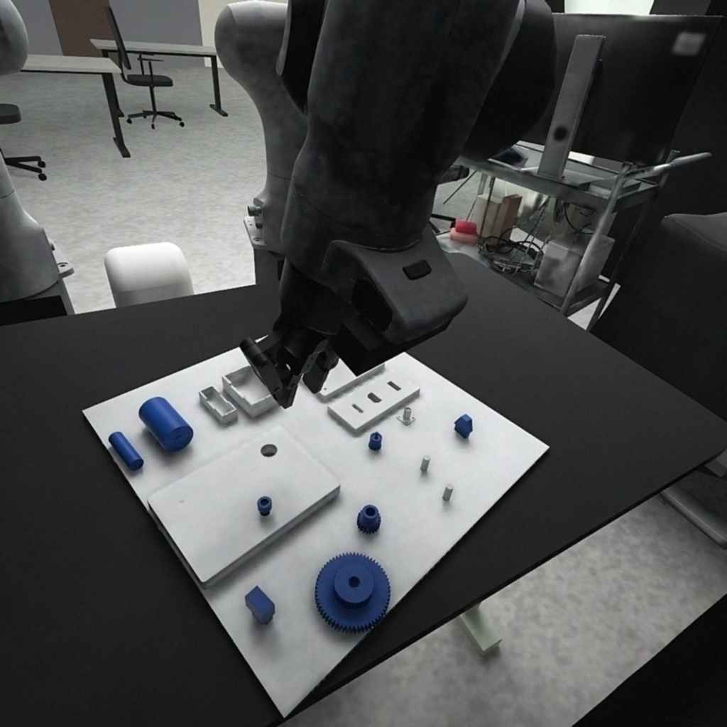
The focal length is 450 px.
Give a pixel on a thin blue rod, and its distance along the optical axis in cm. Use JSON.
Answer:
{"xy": [125, 449], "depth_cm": 45.8}

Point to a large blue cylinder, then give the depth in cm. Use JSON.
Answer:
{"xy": [162, 417], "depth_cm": 47.2}

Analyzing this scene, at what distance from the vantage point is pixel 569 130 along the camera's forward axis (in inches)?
51.66

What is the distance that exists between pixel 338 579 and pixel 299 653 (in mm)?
58

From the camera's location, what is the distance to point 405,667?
1179mm

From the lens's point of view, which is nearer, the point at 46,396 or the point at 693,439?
the point at 46,396

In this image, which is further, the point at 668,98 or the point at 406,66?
the point at 668,98

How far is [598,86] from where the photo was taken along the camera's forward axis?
127.8cm

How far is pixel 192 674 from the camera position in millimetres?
331

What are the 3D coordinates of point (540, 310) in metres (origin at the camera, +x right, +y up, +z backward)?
(0.316, 0.094, -0.806)

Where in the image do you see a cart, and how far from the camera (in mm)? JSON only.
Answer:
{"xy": [495, 258], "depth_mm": 1767}

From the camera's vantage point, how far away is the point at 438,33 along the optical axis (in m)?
0.181

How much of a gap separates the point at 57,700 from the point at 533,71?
0.521 metres

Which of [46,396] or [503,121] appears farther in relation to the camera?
[46,396]

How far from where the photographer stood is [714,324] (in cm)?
135.5

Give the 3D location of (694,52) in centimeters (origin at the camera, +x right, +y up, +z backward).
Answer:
(81.1, 76.1, -110.5)

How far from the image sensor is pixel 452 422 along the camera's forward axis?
55.2cm

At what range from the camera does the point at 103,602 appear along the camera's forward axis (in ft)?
1.193

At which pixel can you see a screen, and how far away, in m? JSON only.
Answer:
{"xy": [618, 70], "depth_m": 1.233}

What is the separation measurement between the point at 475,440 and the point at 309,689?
0.305 metres

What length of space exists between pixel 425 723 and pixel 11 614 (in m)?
1.088

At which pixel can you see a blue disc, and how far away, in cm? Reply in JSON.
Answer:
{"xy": [360, 608], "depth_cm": 36.3}
